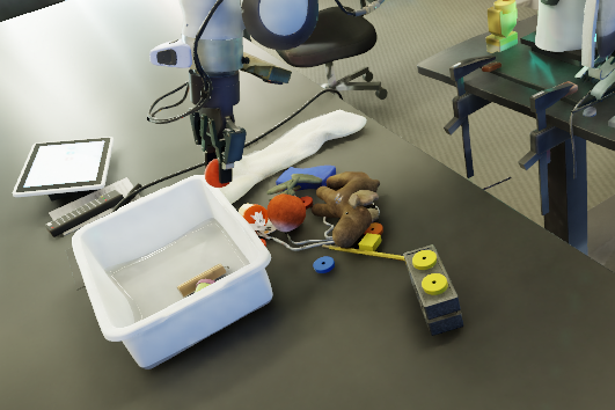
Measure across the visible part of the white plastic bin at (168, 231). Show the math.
True size: about 26.7 cm
Edges: (93, 309), (253, 229)
Size in the image = sqrt((253 - 93)^2 + (309 - 229)^2) = 179 px
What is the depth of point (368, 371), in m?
0.859
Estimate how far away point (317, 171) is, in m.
1.279
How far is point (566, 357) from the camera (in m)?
0.804
